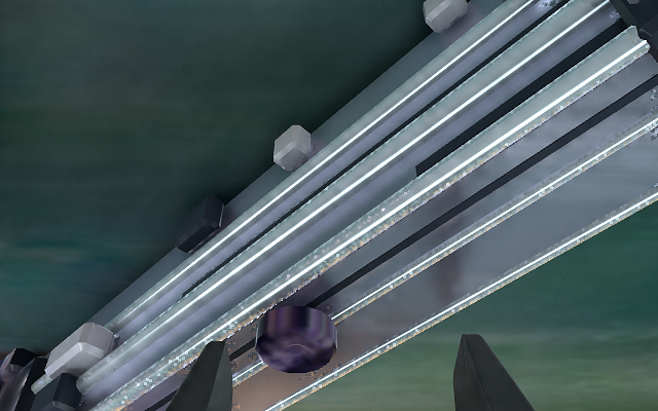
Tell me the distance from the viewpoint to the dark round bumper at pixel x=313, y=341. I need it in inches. 4.6
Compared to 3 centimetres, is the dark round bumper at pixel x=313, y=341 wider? nope
